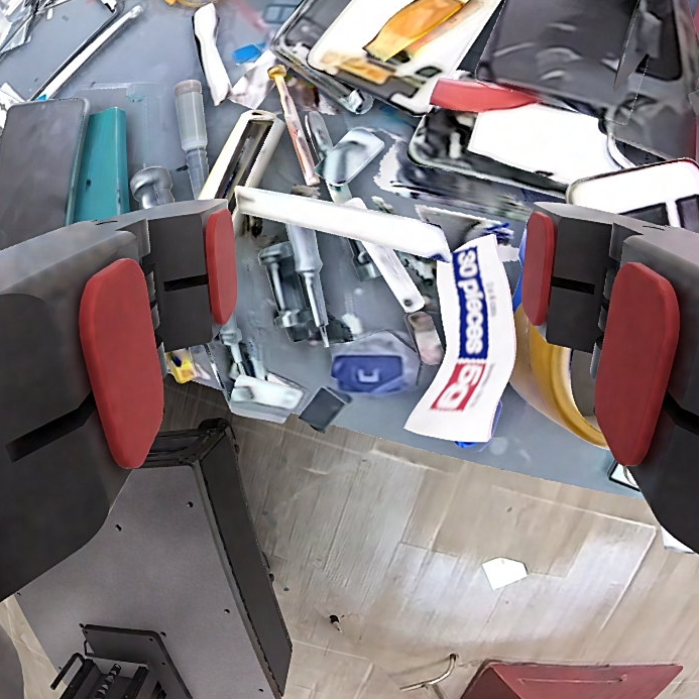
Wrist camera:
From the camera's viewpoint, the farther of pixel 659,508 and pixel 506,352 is pixel 506,352.
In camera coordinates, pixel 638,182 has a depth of 19 centimetres.
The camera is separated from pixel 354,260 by 25 centimetres.
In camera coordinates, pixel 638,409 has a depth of 7 centimetres.
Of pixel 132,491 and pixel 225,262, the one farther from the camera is pixel 132,491.
